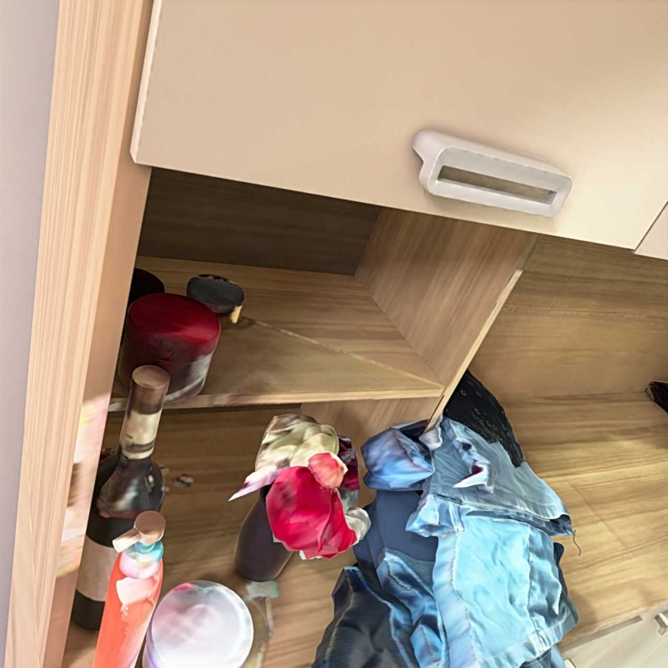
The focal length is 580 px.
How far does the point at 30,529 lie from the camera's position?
0.662 m

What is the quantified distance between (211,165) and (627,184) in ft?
1.003

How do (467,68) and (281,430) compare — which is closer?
(467,68)

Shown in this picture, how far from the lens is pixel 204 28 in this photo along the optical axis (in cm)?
24.2

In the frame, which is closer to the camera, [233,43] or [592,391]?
[233,43]

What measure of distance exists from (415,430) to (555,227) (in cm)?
34.3

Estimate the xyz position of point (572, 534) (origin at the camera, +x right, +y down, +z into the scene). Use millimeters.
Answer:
(301, 253, 728)

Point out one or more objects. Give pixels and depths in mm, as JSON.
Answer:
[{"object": "pump bottle", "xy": [126, 639], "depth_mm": 429}, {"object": "light blue jeans", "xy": [462, 454], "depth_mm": 664}, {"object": "blue garment", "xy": [394, 445], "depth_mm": 668}]

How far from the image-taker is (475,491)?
2.182 feet

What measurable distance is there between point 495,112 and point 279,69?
0.134 m

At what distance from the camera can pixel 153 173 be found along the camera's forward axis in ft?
2.029

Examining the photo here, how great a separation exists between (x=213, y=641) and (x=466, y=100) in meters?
0.503

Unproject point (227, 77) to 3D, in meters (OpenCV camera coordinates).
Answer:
(-0.047, -0.115, 0.258)

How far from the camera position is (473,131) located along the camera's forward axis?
33.1 centimetres

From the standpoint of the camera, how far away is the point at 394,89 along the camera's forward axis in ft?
0.968

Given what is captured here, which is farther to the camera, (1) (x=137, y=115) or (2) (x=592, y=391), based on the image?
(2) (x=592, y=391)

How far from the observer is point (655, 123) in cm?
39.1

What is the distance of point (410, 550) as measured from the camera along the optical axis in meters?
0.658
